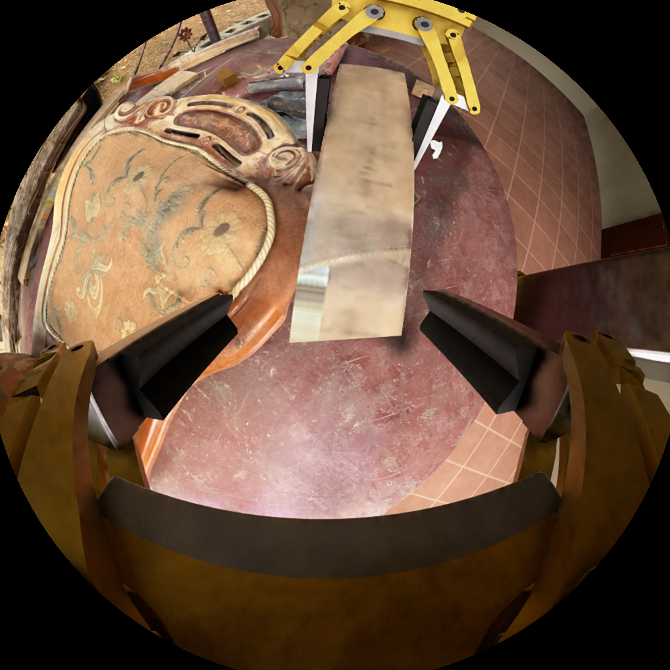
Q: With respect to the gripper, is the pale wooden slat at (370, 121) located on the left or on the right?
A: Right.
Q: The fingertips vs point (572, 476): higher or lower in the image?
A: In the image, the fingertips appear higher than point (572, 476).
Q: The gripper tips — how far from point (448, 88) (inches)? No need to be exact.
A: 7 inches.
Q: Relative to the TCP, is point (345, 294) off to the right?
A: Yes.
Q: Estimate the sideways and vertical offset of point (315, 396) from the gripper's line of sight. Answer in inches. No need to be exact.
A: 1 inch left, then 6 inches down.
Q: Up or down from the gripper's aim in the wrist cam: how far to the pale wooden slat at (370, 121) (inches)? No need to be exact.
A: 5 inches up.
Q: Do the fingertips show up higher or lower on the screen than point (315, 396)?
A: In the photo, the fingertips appear higher than point (315, 396).
